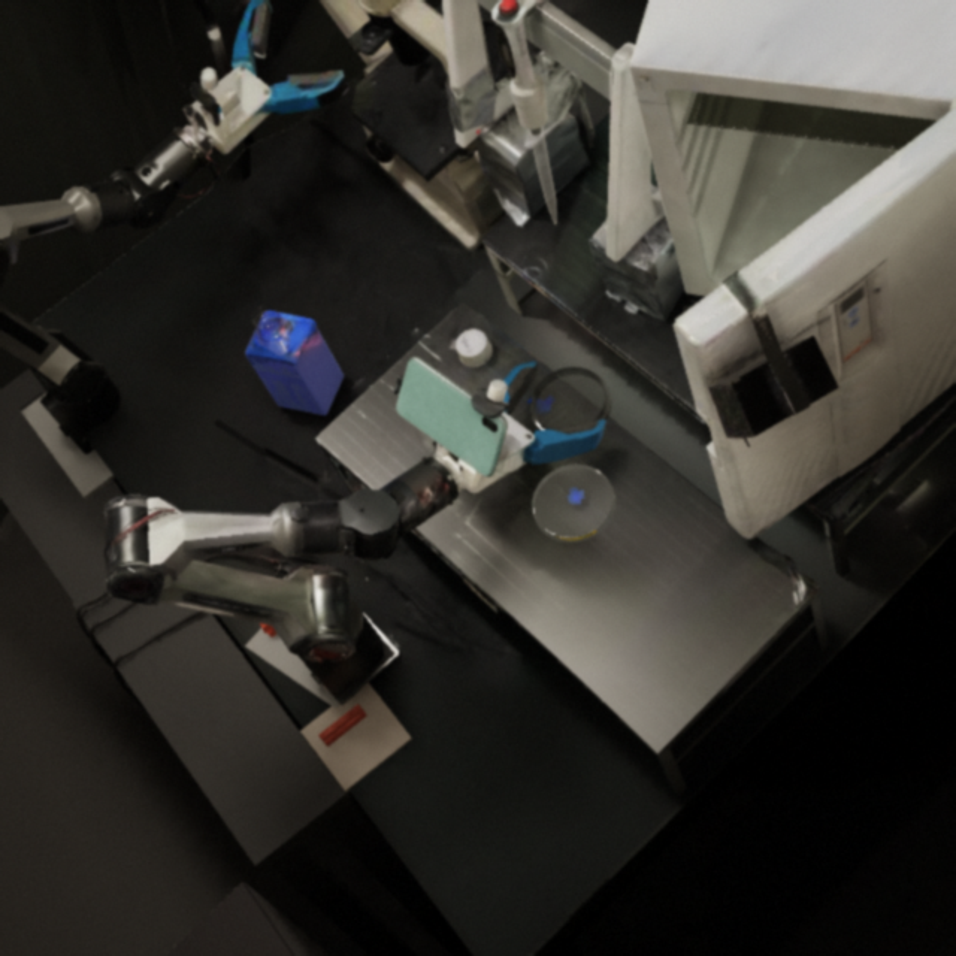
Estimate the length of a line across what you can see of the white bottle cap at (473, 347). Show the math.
True size ~ 4.5 cm
Edges: (465, 331), (482, 365)
Apparent size = sqrt((482 - 465)**2 + (365 - 331)**2) = 38 px
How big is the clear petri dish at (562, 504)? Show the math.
True size ~ 9.6 cm
Edges: (531, 503), (615, 503)
Apparent size = 615 - 531 = 84 px
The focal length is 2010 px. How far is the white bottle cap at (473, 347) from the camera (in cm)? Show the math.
Depth = focal length * true size / apparent size = 2010 * 4.5 / 38 = 238.0 cm
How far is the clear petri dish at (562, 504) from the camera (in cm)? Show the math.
Depth = focal length * true size / apparent size = 2010 * 9.6 / 84 = 229.7 cm
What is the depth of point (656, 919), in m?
2.95
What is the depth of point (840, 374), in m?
2.00
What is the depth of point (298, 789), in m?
2.38
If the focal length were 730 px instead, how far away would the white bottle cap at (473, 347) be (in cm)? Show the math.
Depth = focal length * true size / apparent size = 730 * 4.5 / 38 = 86.4 cm
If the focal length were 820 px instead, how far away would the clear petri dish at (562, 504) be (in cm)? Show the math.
Depth = focal length * true size / apparent size = 820 * 9.6 / 84 = 93.7 cm
